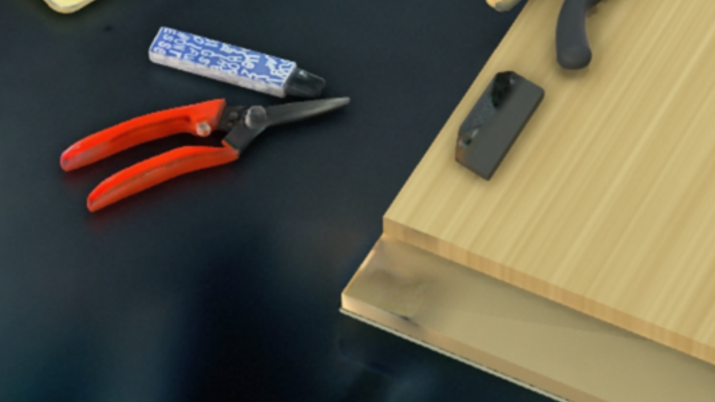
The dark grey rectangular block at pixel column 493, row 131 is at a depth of 2.0 meters.
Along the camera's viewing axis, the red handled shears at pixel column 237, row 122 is 2.1 meters out.
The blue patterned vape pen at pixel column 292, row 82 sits 2.1 meters from the camera.
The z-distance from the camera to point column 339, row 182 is 2.0 meters.
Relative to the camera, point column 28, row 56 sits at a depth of 2.1 meters.
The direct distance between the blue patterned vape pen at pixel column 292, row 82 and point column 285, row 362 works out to 0.2 meters.
